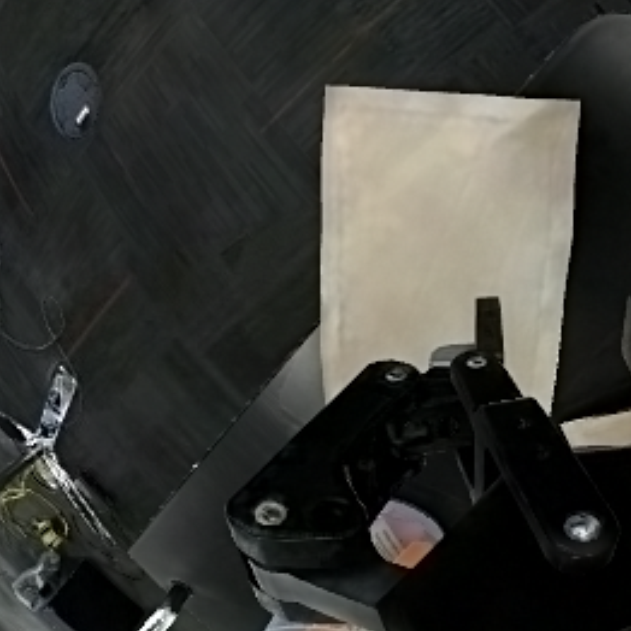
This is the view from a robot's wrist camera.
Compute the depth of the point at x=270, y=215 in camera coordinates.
133.2 cm

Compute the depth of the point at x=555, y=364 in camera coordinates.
22.3 cm

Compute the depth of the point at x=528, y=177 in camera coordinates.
19.4 cm

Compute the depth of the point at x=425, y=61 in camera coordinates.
107.1 cm

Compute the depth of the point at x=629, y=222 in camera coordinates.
19.1 cm

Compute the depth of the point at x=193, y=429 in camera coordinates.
169.7 cm

